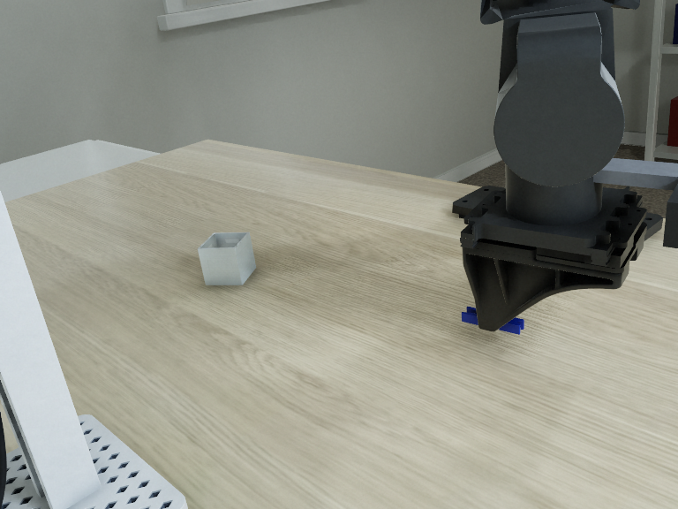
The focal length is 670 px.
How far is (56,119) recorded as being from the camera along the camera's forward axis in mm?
1785

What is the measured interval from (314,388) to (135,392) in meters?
0.134

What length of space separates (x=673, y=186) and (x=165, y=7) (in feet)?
5.981

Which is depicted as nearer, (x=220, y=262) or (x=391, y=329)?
(x=391, y=329)

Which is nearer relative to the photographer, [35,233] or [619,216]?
[619,216]

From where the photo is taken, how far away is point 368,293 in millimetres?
589

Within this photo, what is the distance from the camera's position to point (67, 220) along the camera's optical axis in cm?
88.2

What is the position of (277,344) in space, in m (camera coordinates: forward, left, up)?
(0.529, 0.048, -0.071)

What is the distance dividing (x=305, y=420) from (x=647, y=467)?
204mm

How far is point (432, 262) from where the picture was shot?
2.068 ft

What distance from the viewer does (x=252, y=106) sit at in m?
2.213

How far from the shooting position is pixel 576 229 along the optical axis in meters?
0.389

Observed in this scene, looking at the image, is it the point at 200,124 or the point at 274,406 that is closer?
the point at 274,406

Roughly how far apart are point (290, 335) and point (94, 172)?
81.4cm

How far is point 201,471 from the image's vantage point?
0.404 metres

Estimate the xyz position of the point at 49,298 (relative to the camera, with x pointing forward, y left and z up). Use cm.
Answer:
(66.2, 28.5, -4.3)

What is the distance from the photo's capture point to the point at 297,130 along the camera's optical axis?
2365 mm
